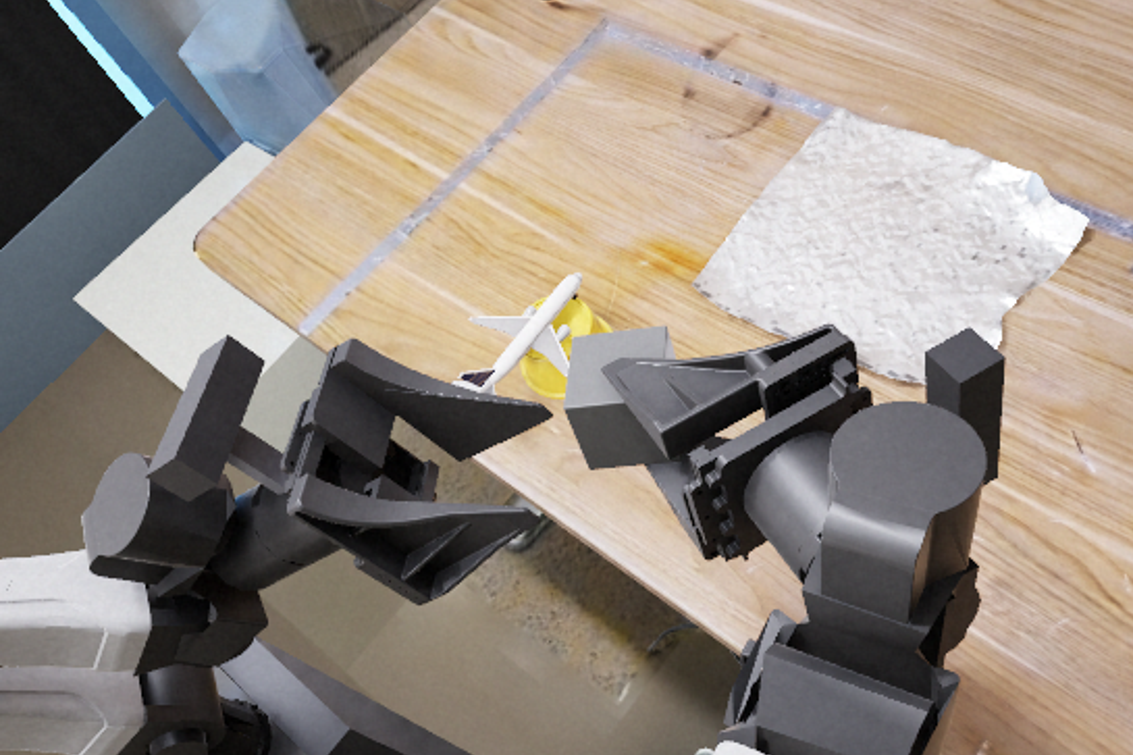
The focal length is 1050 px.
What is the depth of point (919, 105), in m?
0.980
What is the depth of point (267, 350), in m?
1.928
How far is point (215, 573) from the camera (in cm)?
62.5
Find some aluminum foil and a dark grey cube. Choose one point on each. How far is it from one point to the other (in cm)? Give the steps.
Aluminum foil: at (971, 229), depth ≈ 90.0 cm
Dark grey cube: at (595, 427), depth ≈ 54.2 cm
Difference in the image plane ≈ 34.9 cm
Depth difference = 90.0 − 54.2 = 35.8 cm
Distance = √(difference in the image plane² + depth difference²) = √(34.9² + 35.8²) = 50.0 cm
